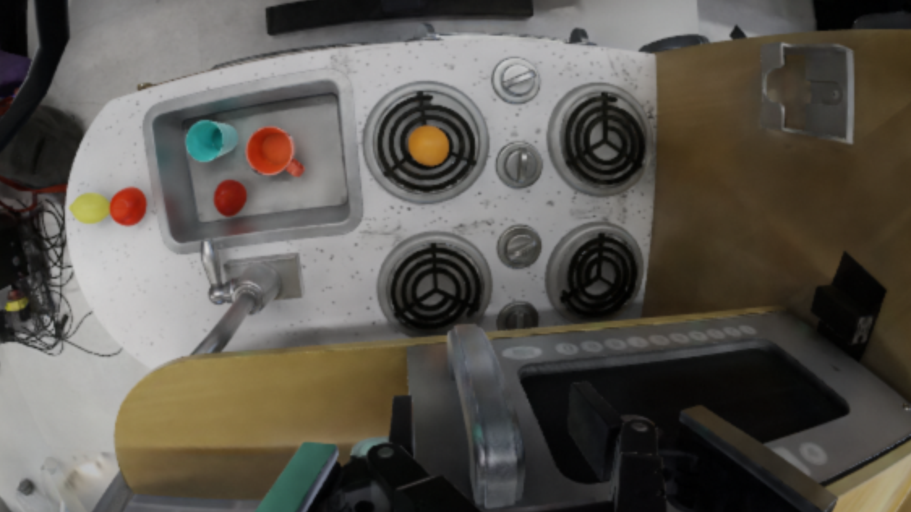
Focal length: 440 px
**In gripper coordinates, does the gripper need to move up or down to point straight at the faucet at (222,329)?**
In the tool frame, the vertical direction toward the faucet at (222,329) is down.

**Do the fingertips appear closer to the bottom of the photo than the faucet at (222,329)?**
Yes.

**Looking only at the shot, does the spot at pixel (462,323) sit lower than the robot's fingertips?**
No.

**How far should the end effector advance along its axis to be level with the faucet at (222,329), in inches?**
About 7.6 in.

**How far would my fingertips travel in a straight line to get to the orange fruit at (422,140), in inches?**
Around 12.2 in, I'd say.

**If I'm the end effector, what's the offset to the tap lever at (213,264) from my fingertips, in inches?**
Move the gripper 9.7 in to the left, 0.5 in up and 11.6 in forward.

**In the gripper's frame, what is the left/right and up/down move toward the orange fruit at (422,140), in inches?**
To line the gripper up with the orange fruit at (422,140) in its own frame, it should move 0.8 in to the left and 5.2 in up.

